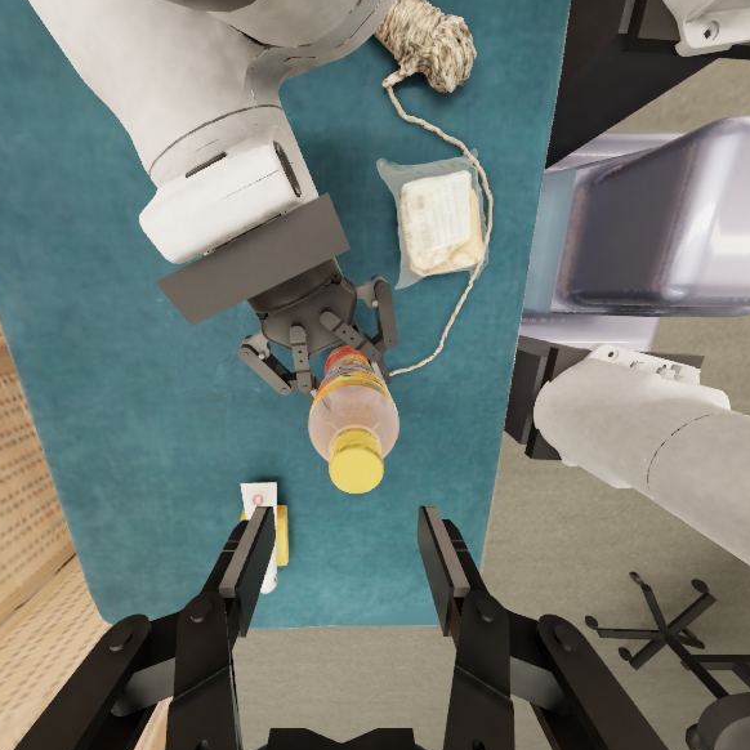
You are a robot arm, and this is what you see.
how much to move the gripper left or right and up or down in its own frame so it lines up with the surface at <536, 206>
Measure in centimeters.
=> The in-plane displacement from the gripper axis to the surface at <536, 206> amounts to 23.2 centimeters to the right and 20.9 centimeters up.
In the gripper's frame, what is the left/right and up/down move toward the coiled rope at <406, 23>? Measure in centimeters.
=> The gripper should go 5.5 centimeters to the right and 35.3 centimeters up.
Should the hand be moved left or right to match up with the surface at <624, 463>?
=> right
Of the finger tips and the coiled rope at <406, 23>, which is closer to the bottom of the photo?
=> The finger tips are closer to the bottom edge than the coiled rope at <406, 23>.
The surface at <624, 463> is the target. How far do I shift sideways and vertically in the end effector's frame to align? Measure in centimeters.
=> To center the surface at <624, 463> on the tool axis, the gripper moves 28.7 centimeters to the right and 6.7 centimeters down.
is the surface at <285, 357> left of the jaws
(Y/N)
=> Y
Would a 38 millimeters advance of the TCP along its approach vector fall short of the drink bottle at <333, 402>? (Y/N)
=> Y
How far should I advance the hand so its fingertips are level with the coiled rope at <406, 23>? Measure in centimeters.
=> About 22.6 centimeters along the axis.
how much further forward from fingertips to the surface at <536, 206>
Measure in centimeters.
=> Approximately 26.7 centimeters.
